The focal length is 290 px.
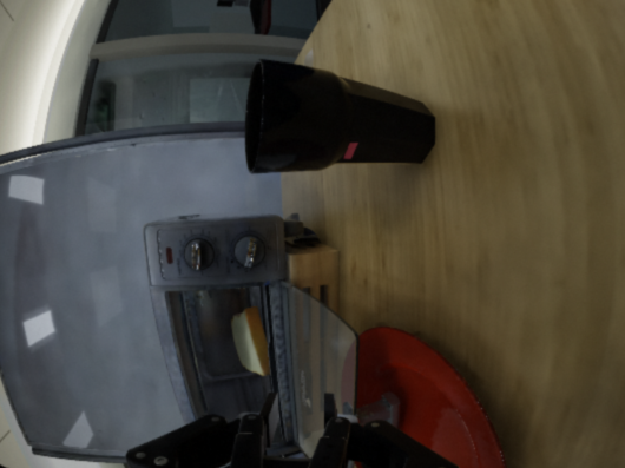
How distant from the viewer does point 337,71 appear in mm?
343

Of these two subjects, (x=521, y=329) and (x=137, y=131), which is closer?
(x=521, y=329)

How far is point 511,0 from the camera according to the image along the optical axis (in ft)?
0.358

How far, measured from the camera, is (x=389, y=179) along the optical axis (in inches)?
10.19

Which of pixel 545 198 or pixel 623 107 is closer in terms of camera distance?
pixel 623 107

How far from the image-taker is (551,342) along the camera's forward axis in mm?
112

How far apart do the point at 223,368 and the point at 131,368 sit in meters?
0.378

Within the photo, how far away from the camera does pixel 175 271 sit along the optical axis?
1.068 feet

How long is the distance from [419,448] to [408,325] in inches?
5.96

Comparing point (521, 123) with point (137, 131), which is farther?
point (137, 131)

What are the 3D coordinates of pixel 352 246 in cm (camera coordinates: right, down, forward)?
(4.6, 1.5, 33.8)

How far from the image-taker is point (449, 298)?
0.192 m

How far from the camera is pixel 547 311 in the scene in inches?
4.61

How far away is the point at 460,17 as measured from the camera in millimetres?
151

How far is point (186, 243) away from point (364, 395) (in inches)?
10.70

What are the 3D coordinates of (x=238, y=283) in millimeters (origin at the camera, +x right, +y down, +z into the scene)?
(-89, 59, 341)

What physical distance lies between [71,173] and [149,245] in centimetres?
64.9
